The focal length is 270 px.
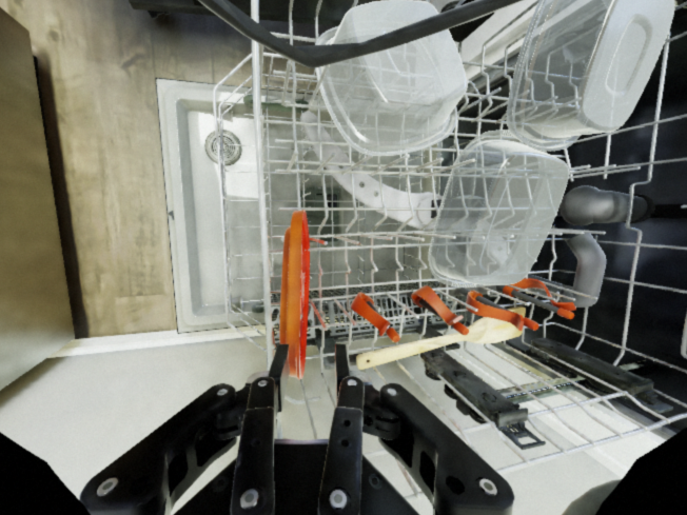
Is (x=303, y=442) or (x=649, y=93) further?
(x=649, y=93)

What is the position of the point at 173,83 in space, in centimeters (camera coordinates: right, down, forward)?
(-39.0, -39.1, 55.8)

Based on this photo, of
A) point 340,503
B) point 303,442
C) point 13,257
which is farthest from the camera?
point 13,257

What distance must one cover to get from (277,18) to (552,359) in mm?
986

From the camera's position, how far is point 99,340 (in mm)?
706

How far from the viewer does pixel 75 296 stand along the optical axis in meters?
0.695

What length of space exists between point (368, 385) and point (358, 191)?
30.8cm

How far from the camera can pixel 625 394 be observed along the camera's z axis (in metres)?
0.382

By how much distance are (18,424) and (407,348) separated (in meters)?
0.681

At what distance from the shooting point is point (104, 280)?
713 millimetres

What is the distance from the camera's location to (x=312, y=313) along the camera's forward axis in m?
0.530

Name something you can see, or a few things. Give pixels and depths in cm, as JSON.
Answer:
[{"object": "wooden spatula", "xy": [490, 331], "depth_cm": 46.9}, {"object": "dishwasher rack", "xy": [602, 387], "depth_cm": 41.4}, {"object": "clear container", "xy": [594, 86], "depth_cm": 27.6}, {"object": "red plastic lid", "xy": [299, 239], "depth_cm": 22.3}]

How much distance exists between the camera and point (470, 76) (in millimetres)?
630

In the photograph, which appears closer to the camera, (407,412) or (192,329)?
(407,412)

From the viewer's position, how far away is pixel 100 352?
0.663 metres

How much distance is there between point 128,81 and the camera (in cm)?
66.5

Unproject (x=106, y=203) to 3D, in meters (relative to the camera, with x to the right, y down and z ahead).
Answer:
(-0.672, -0.150, 0.689)

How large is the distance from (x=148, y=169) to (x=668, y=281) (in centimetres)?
147.2
